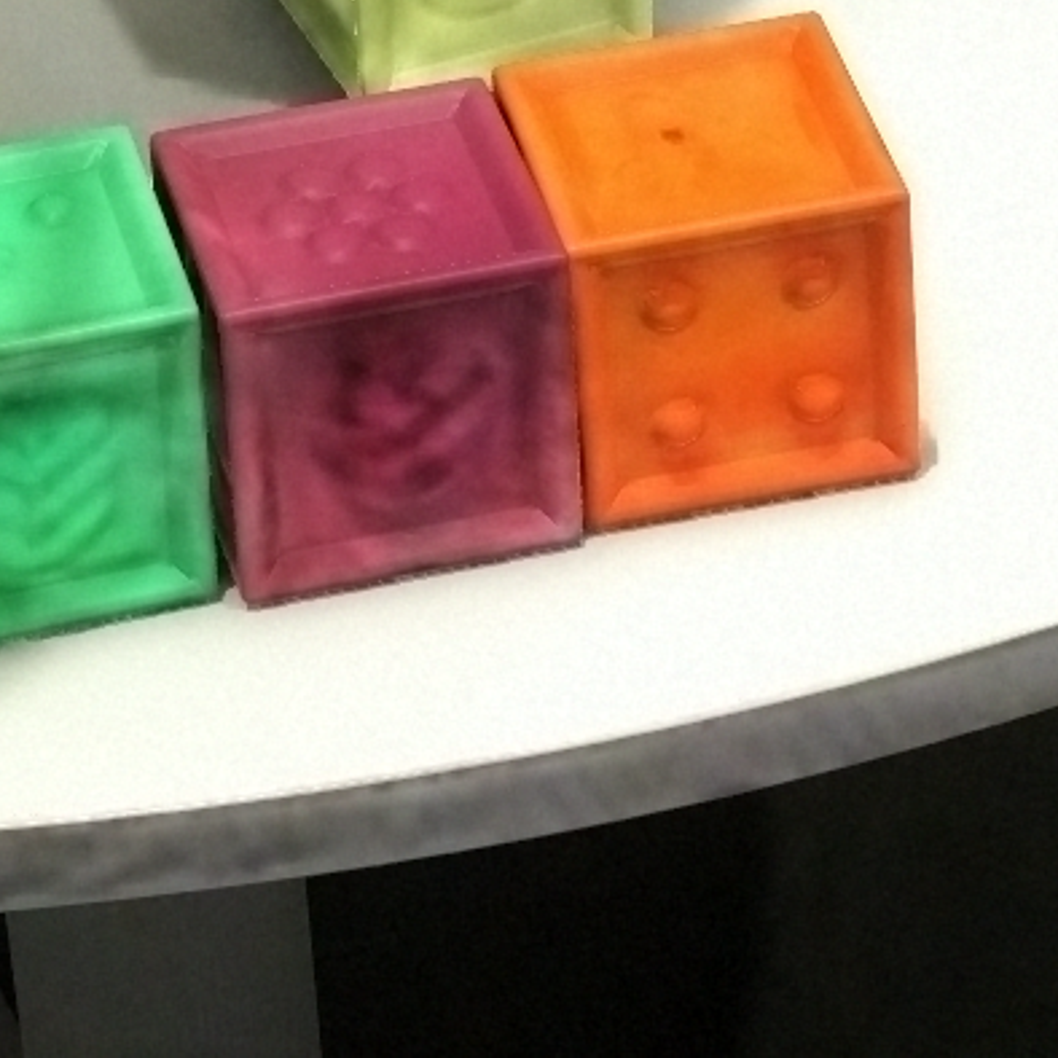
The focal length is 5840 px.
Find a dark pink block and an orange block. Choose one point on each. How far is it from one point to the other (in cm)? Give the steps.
Dark pink block: at (401, 267), depth ≈ 87.2 cm
Orange block: at (782, 245), depth ≈ 88.2 cm
Offset in the image plane ≈ 5.7 cm
Depth offset = 88.2 − 87.2 = 1.0 cm
Distance = √(offset in the image plane² + depth offset²) = √(5.7² + 1.0²) = 5.8 cm
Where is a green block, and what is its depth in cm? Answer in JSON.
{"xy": [57, 503], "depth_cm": 87.4}
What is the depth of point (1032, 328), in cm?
94.2
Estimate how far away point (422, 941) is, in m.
1.949
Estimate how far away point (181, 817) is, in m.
0.850
